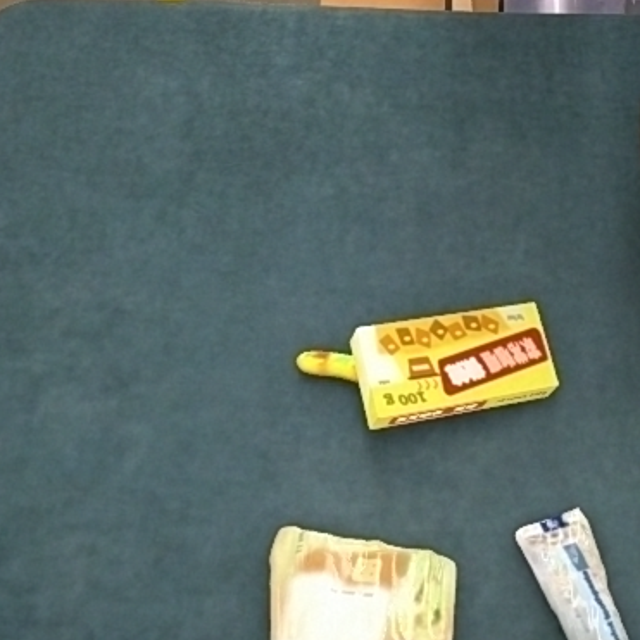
The distance from the camera to the beige snack bag at (326, 597) is 36 inches.
Of point (613, 9) and point (413, 616), the camera is farther from point (613, 9).
Seen from the camera, point (85, 623) lies at a depth of 37 inches.
The depth of point (326, 123) is 44 inches.
Point (197, 447) has a depth from the camera of 39 inches.
Point (577, 554) and point (413, 616) sit about 5 inches from each other.
